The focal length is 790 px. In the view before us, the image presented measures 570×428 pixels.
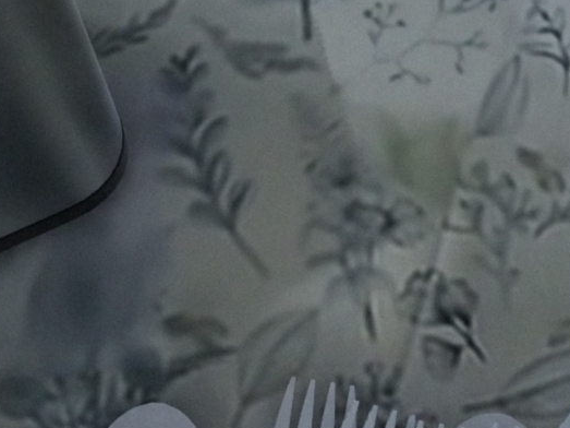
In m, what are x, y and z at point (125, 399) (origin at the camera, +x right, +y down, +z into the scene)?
(-0.043, 0.050, 0.212)

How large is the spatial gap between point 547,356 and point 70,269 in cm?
13.8

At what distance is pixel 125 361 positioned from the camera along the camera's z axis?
21.7 cm

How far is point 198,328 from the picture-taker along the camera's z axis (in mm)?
221

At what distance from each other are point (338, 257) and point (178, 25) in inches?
3.69

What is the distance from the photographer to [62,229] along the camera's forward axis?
23.3 centimetres

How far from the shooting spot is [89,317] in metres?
0.222

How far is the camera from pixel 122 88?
0.827 feet

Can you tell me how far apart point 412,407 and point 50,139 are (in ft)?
0.381

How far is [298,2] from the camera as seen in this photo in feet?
0.872

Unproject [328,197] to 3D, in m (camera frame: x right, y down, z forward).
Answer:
(0.013, -0.005, 0.237)

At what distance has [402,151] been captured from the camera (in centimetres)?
24.3

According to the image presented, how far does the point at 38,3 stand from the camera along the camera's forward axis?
165 mm

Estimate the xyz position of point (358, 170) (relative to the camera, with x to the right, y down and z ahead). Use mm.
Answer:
(22, -13, 241)

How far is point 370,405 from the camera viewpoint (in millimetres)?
211
